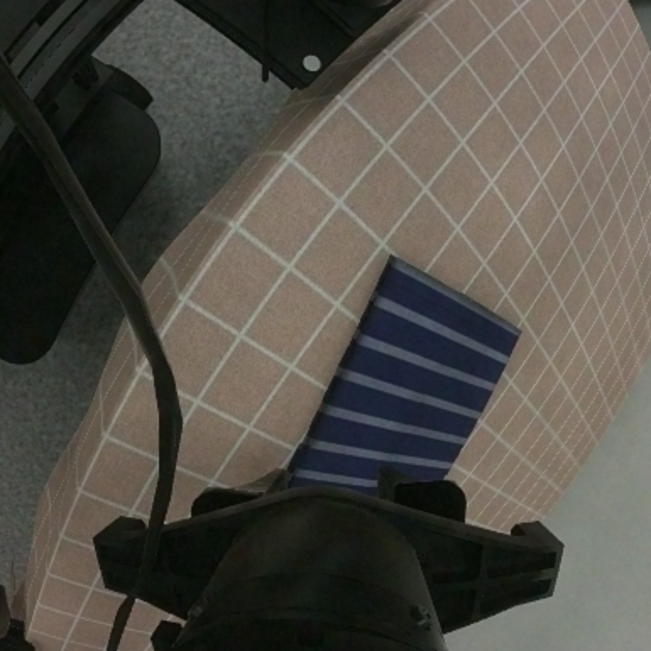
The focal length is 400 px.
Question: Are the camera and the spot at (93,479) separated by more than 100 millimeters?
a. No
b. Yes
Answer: b

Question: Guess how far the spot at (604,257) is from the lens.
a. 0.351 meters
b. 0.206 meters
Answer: a

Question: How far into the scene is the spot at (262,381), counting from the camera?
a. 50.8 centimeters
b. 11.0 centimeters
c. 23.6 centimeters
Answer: c

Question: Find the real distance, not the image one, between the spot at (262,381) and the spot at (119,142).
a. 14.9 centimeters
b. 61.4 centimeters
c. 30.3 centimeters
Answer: b

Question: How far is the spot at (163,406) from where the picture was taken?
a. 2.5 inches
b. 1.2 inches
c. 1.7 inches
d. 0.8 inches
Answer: a

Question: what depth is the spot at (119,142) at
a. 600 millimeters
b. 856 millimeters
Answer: a

